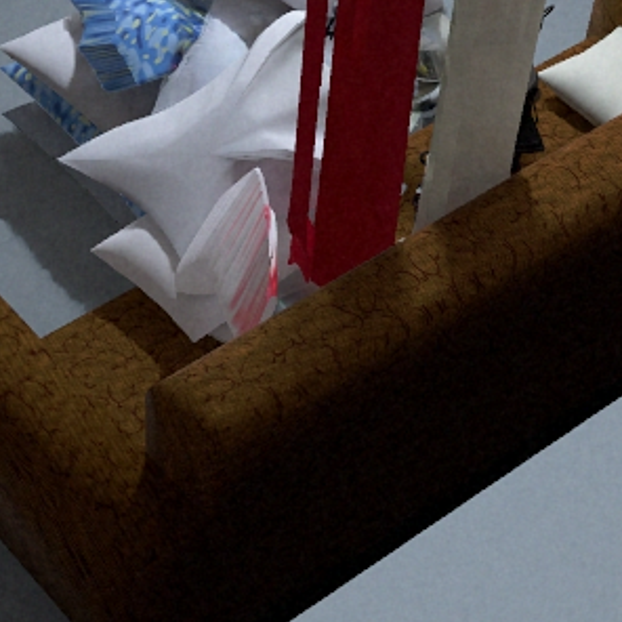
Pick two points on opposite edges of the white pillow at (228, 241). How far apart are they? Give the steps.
Real size: about 18.6 cm
Opposite edges: (202, 224), (277, 272)
Size in pixels = sqrt((277 - 202)^2 + (272 - 224)^2) = 89 px
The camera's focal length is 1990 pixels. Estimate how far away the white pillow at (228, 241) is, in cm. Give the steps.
Distance from the camera = focal length * real size / size in pixels = 1990 * 18.6 / 89 = 415.9 cm
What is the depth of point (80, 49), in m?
4.619
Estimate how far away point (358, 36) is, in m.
3.751
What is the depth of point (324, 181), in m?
4.048
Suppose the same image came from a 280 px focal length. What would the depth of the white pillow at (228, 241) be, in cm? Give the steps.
Distance from the camera = focal length * real size / size in pixels = 280 * 18.6 / 89 = 58.5 cm
